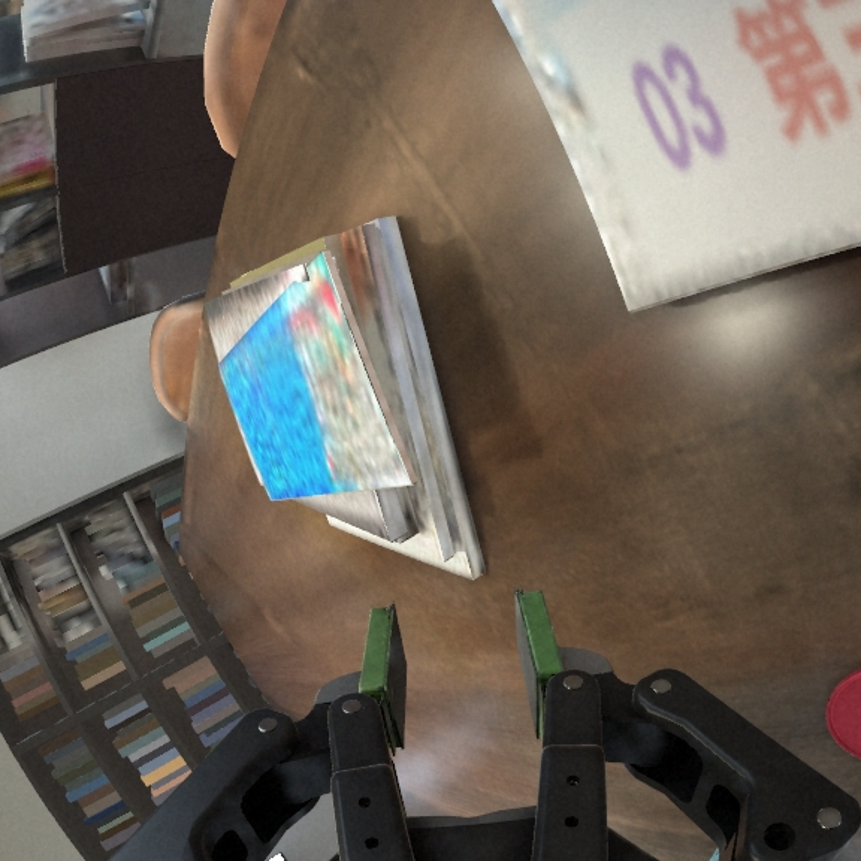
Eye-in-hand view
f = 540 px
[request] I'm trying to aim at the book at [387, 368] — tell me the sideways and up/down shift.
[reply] Left by 39 mm, up by 35 mm
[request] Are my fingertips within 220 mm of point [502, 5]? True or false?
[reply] False
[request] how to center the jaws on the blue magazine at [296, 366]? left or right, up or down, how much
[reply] Left by 106 mm, up by 37 mm
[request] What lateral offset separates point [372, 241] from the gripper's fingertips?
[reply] Left by 48 mm
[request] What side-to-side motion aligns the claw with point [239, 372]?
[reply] Left by 185 mm
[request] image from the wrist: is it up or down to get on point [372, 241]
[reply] Up
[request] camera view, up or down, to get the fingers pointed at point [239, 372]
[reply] Up
